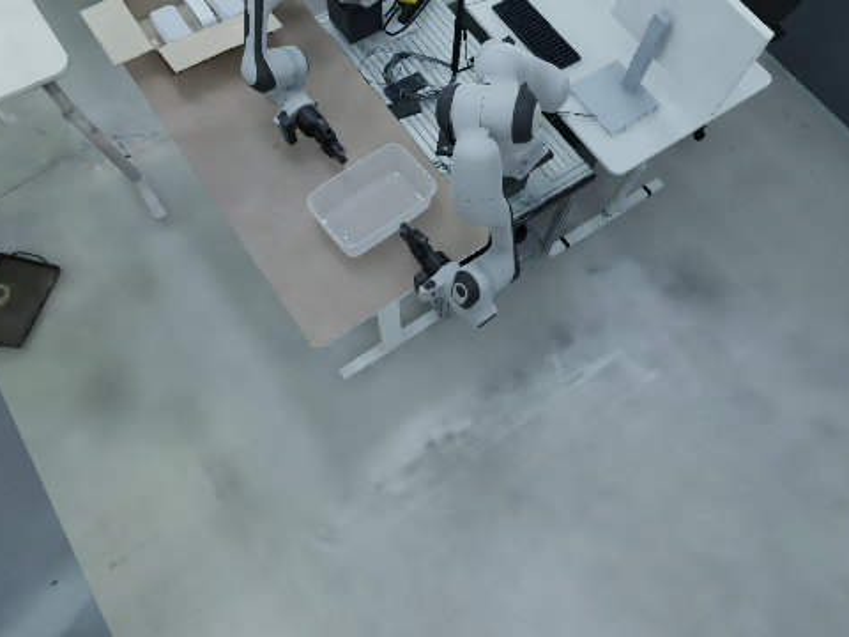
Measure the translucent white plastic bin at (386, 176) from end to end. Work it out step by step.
Real size ≈ 33.3 cm
Edge pixels: (325, 230), (421, 166)
Apparent size = √((421 - 325)² + (230 - 166)²) = 115 px
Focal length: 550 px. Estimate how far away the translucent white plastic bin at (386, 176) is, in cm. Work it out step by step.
Distance = focal length · real size / apparent size = 550 · 33.3 / 115 = 159.3 cm
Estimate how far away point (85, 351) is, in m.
2.275
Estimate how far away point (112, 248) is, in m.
2.437
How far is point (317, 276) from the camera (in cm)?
152.1
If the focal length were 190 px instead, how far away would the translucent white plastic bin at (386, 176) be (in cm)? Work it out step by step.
Distance = focal length · real size / apparent size = 190 · 33.3 / 115 = 55.0 cm
